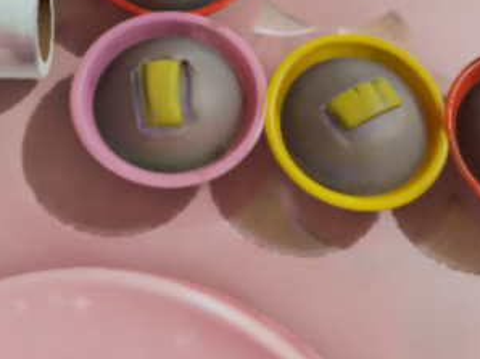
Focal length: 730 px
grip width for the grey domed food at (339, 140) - 0.061 m
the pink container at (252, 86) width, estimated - 0.077 m
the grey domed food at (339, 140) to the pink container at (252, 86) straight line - 0.043 m
